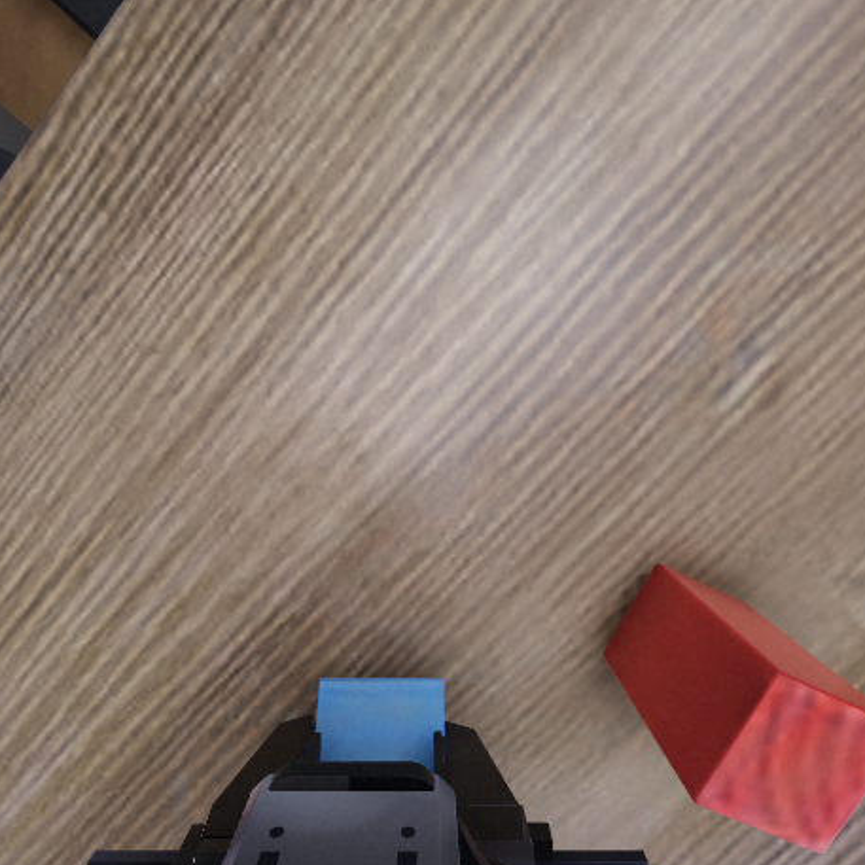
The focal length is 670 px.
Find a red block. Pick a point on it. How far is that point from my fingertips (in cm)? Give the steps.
Where the fingertips would meet: at (382, 759), depth ≈ 16.1 cm
Red block: at (801, 722), depth ≈ 11.7 cm
Forward = object depth - fingertip depth = 11.7 - 16.1 = -4.4 cm
Right of the fingertips ≈ 7.6 cm
Down from the fingertips ≈ -2.3 cm
Total distance = √(forward² + right² + down²) = √((-4.4)² + 7.6² + (-2.3)²) = 9.1 cm
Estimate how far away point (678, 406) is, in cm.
16.2
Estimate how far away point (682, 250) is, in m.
0.153
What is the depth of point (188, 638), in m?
0.173
